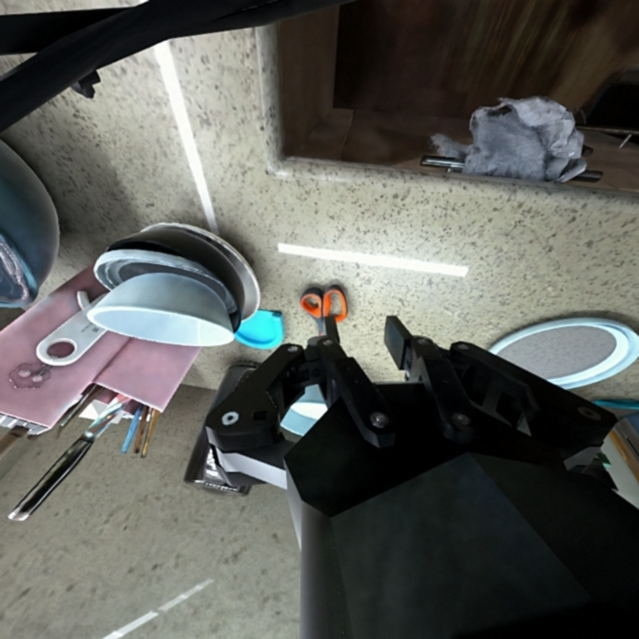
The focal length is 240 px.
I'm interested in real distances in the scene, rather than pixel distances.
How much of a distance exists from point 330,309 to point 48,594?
2.400 feet

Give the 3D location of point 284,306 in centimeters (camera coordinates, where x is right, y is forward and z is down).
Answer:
(-6.0, 39.7, -2.2)

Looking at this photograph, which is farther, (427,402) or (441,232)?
(441,232)

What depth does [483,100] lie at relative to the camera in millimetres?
781

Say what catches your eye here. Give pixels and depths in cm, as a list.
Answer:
- pale blue bowl (158,305): 22.9 cm

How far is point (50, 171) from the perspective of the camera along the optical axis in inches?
11.27

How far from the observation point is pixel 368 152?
1.387 ft

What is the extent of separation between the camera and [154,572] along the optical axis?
45.6 cm

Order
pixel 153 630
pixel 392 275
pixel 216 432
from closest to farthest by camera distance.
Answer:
pixel 216 432, pixel 392 275, pixel 153 630

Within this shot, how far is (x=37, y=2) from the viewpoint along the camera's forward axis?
7.31 inches

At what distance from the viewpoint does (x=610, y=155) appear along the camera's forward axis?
0.503m

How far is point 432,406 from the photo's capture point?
8.3 cm

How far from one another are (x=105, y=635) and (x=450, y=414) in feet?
2.411

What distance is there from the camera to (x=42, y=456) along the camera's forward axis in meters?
0.572

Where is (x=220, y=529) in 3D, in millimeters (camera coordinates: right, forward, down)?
(-210, 502, 447)

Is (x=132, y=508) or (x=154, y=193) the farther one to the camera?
(x=132, y=508)

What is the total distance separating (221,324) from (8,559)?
0.697m

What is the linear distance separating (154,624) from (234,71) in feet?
2.646
